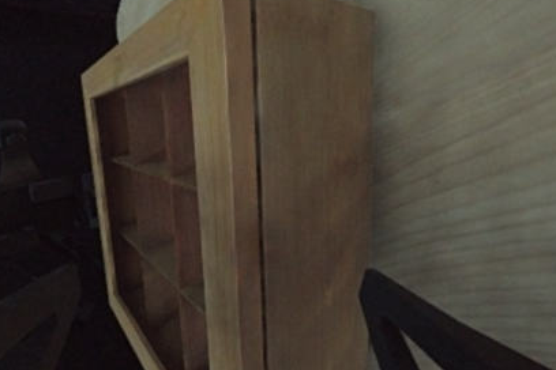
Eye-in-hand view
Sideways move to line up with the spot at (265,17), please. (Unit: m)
About 0.015 metres to the right, I think.
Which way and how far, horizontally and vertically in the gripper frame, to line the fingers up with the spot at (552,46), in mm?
You'd move 106 millimetres to the right and 76 millimetres up.
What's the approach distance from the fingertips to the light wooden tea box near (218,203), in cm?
1.0 centimetres ahead.
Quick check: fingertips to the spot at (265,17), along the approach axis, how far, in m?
About 0.031 metres along the axis.
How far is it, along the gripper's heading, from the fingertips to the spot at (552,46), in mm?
About 21 millimetres, forward only.
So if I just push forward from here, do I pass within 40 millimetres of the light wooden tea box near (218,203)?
Yes
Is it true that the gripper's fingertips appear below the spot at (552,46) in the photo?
Yes.
